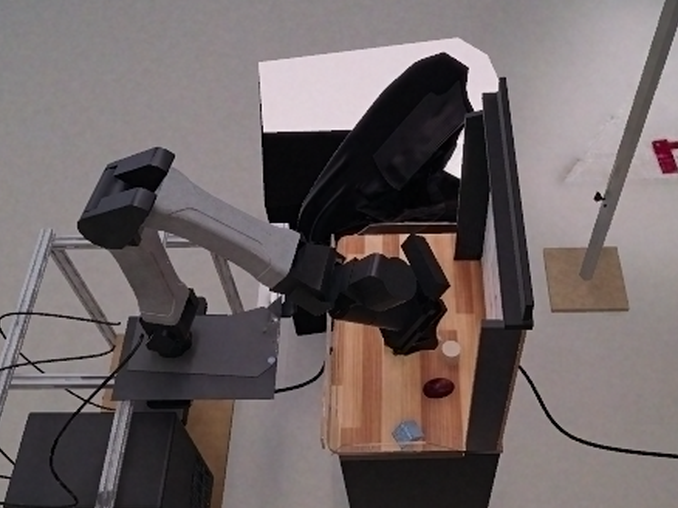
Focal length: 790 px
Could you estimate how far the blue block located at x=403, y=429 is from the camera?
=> 1.15 metres
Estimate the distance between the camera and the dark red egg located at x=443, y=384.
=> 1.19 metres
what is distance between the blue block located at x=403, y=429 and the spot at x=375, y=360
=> 0.13 metres
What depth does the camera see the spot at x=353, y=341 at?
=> 1.26 metres
